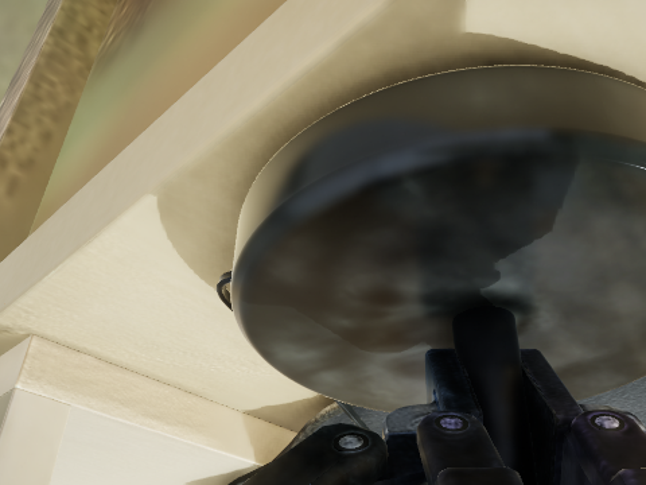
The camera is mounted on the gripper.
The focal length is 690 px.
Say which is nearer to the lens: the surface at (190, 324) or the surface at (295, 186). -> the surface at (295, 186)
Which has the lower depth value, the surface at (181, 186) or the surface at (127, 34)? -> the surface at (181, 186)
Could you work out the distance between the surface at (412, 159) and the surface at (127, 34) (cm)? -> 35.8 cm
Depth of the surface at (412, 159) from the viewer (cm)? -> 12.2 cm
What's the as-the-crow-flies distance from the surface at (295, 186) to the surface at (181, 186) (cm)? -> 4.3 cm
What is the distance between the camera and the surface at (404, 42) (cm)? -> 13.0 cm
